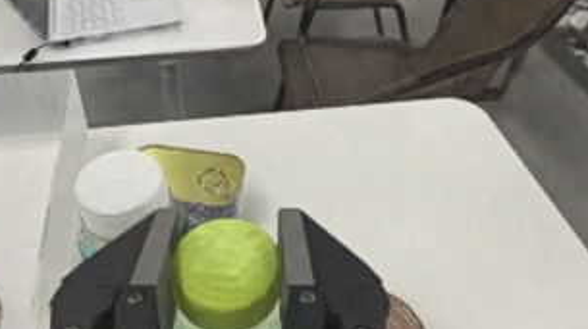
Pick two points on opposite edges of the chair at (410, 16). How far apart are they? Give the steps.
Actual span ≈ 63.3 cm
Endpoints: (299, 22), (570, 9)
Apparent span = √((570 - 299)² + (22 - 9)²) = 271 px
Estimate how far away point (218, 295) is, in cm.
11.8
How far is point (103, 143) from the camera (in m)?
0.486
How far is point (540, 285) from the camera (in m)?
0.364
